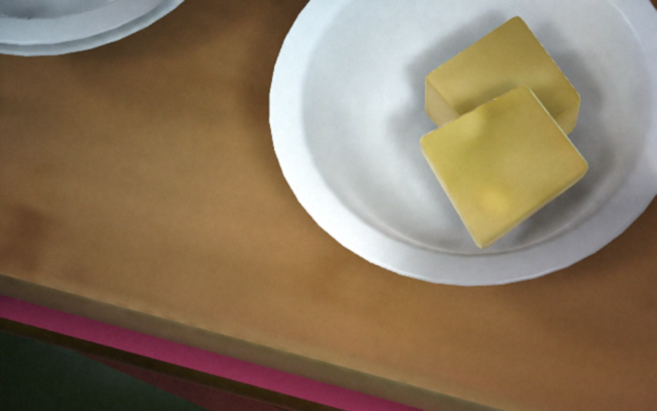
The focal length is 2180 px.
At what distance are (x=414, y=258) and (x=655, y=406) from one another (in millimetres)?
68

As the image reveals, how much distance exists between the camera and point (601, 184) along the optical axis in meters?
0.512

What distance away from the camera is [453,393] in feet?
1.672

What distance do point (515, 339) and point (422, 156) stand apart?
2.05 inches

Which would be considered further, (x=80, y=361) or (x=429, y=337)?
(x=80, y=361)

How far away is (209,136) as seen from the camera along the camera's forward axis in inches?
21.51

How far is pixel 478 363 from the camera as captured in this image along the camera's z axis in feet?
1.681

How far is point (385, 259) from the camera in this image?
1.605ft

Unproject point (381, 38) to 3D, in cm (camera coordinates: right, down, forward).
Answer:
(1.3, -4.1, 53.2)

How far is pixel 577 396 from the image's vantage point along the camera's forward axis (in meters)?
0.506

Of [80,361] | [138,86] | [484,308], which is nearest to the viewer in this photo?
[484,308]

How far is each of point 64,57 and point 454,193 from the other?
0.122 metres

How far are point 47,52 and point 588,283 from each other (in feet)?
0.461

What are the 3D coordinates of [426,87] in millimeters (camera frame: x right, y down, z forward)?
(23, -28, 518)

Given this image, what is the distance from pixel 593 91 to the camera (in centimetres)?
52.8

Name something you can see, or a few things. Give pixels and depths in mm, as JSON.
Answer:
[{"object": "potato cube", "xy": [491, 142], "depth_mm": 496}]

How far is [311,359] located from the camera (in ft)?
1.698

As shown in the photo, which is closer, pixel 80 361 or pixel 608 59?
pixel 608 59
